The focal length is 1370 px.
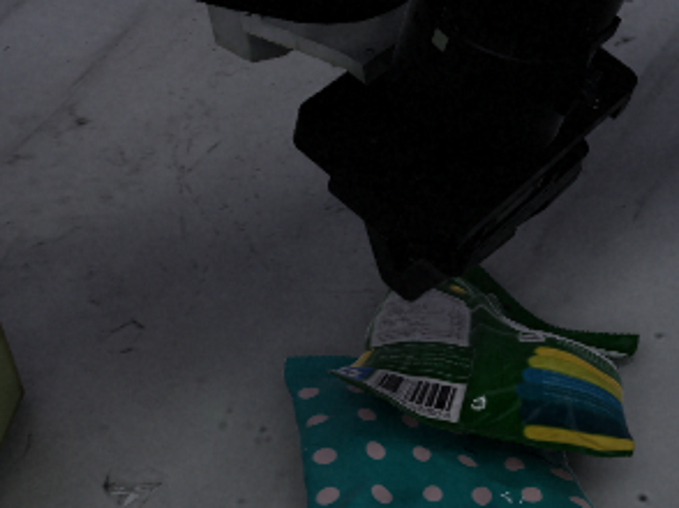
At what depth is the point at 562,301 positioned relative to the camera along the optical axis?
65.3 cm

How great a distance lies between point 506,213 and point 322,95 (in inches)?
2.64

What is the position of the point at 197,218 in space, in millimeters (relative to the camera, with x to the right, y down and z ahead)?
(-75, -19, 723)

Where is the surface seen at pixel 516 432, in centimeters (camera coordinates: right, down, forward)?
(6.8, 6.9, 52.9)

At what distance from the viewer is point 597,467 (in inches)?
22.70

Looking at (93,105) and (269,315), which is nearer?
(269,315)

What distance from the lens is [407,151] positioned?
1.346 ft

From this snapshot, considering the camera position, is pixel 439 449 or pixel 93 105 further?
pixel 93 105

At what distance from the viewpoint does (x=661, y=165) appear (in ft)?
2.38

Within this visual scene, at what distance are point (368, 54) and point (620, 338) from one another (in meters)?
0.25

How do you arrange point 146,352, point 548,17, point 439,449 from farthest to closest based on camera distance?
point 146,352, point 439,449, point 548,17

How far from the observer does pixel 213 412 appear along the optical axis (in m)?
0.62

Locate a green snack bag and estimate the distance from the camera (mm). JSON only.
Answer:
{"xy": [500, 384], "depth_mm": 546}

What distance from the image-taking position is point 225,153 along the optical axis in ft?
2.51

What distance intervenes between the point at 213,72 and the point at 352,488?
0.36 meters

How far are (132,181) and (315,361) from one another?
0.20 metres

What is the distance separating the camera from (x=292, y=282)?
2.228 ft

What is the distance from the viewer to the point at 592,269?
66.8cm
